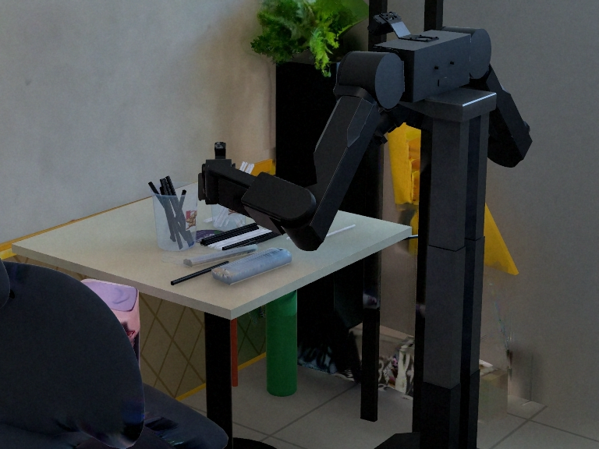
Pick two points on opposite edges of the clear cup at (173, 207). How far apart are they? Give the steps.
Actual size ≈ 19.9 cm
Edges: (173, 181), (173, 250)
Size in pixels = 250 - 181 = 69 px
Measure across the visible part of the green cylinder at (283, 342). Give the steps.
Actual size ≈ 10.4 cm
Edges: (266, 342), (297, 342)
Size in pixels = 297 - 266 = 31 px
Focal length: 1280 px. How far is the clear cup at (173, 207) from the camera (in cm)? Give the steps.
Depth = focal length * actual size / size in pixels = 1280 * 19.9 / 69 = 369.2 cm
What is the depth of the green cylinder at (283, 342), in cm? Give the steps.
Depth = focal length * actual size / size in pixels = 1280 * 10.4 / 31 = 429.4 cm
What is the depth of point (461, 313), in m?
3.003
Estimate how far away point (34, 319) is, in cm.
292.8
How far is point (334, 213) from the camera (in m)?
2.642
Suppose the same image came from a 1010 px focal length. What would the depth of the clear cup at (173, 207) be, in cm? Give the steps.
Depth = focal length * actual size / size in pixels = 1010 * 19.9 / 69 = 291.3 cm
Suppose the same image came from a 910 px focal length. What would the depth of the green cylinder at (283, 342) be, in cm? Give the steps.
Depth = focal length * actual size / size in pixels = 910 * 10.4 / 31 = 305.3 cm
